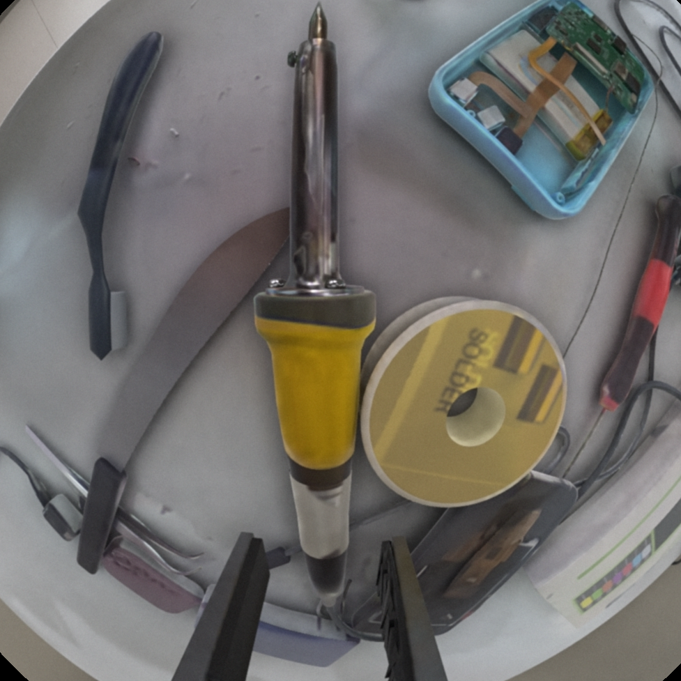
Relative to the camera, the dark slender utensil at 126,101 sits at a depth of 7 centimetres.
The image puts the point at 148,531 at a depth of 12 centimetres.
Seen from the camera, the point at 153,235 lies at a depth of 10 centimetres.
From the viewpoint of this photo, the point at 109,514 is 11 centimetres away.
